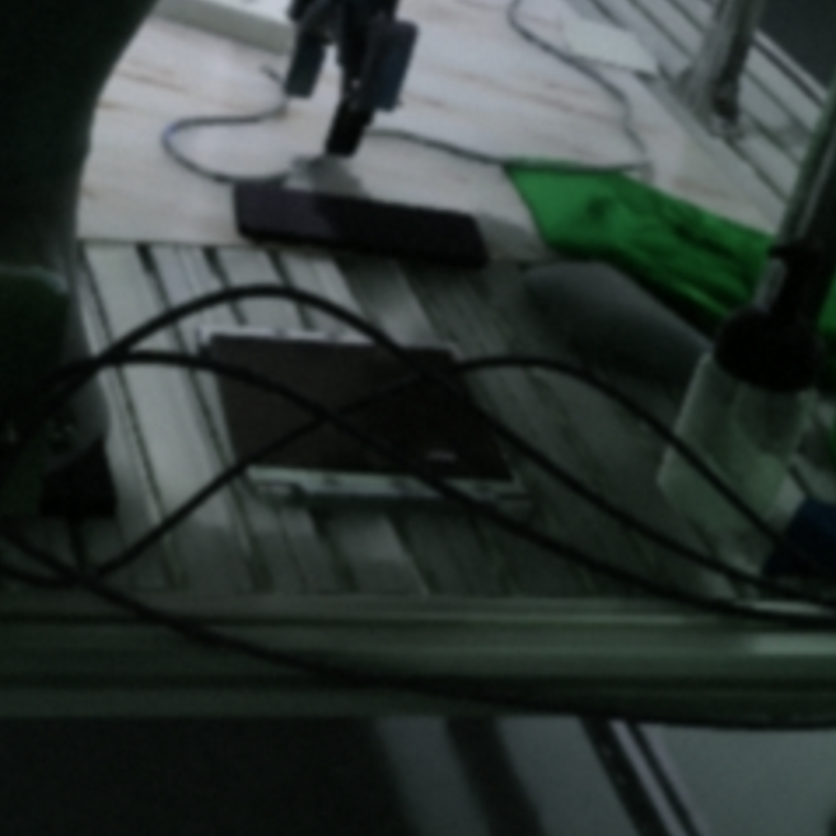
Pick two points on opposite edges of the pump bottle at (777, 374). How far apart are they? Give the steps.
Physical size: about 5.8 cm
Endpoints: (714, 349), (814, 389)
Size in pixels = sqrt((814 - 714)^2 + (389 - 349)^2) = 108 px
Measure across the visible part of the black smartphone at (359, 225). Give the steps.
Physical size: about 17.3 cm
Endpoints: (234, 209), (485, 243)
Size in pixels = sqrt((485 - 234)^2 + (243 - 209)^2) = 253 px
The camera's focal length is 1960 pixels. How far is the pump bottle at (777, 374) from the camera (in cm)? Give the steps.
Distance = focal length * physical size / size in pixels = 1960 * 5.8 / 108 = 105.3 cm
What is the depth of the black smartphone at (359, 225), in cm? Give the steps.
Distance = focal length * physical size / size in pixels = 1960 * 17.3 / 253 = 134.0 cm
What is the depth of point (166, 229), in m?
1.29
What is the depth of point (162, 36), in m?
1.58
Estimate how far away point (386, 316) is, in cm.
124.8
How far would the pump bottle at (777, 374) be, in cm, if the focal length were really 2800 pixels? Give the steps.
Distance = focal length * physical size / size in pixels = 2800 * 5.8 / 108 = 150.4 cm
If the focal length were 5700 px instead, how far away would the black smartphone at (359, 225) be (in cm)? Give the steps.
Distance = focal length * physical size / size in pixels = 5700 * 17.3 / 253 = 389.8 cm
